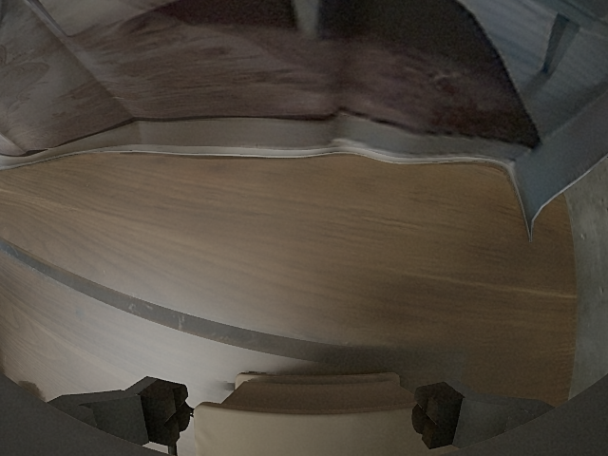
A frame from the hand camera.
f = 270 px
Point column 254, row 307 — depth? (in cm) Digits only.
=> 24.3
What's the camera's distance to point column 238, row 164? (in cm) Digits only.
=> 29.4
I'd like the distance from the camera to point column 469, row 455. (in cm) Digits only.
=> 2.6
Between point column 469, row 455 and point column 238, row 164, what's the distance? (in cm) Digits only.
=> 30.5
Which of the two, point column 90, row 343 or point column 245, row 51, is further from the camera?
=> point column 90, row 343
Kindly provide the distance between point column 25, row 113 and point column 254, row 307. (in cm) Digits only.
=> 36.3
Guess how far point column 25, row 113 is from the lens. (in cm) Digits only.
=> 17.8
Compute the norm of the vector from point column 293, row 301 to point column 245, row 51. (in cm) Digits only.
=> 21.4
